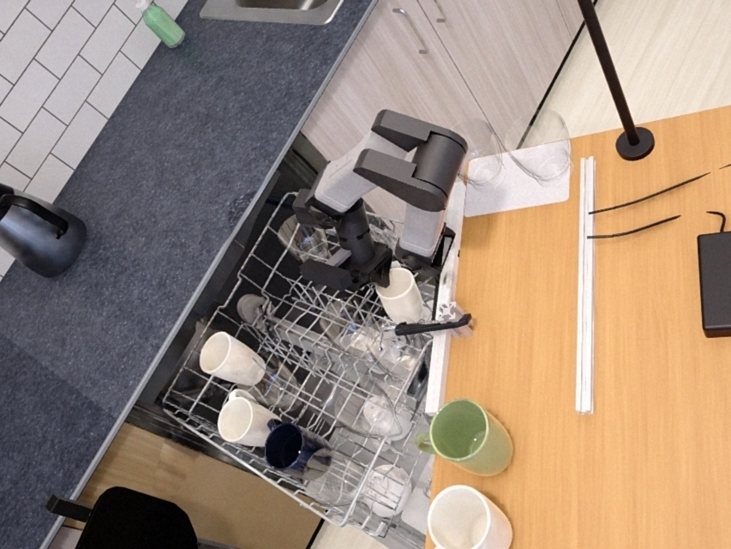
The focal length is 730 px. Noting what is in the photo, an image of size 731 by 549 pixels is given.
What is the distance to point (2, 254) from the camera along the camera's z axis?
5.454 ft

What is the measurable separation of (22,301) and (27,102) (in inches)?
17.53

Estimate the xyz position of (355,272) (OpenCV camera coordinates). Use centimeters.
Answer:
(-1.7, -0.4, 122.4)

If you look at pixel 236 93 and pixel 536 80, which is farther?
pixel 536 80

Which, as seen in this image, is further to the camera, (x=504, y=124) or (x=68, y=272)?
(x=504, y=124)

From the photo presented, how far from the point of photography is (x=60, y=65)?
5.416ft

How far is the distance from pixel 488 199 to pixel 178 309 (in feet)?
1.933

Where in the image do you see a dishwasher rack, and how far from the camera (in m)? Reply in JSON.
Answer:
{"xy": [260, 319], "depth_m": 1.560}

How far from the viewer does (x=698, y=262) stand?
0.967 meters

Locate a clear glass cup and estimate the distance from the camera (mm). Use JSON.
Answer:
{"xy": [275, 377], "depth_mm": 1429}

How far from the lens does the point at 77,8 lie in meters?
1.646

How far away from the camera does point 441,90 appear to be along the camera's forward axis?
1752mm

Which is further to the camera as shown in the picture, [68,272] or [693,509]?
[68,272]

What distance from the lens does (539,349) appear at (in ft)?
3.463

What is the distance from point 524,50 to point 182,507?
56.54 inches

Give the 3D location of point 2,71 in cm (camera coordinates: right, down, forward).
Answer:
(-78.6, -43.9, 156.1)

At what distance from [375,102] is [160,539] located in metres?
0.975

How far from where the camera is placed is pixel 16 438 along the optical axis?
1385 mm

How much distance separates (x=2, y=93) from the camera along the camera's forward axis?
1.573m
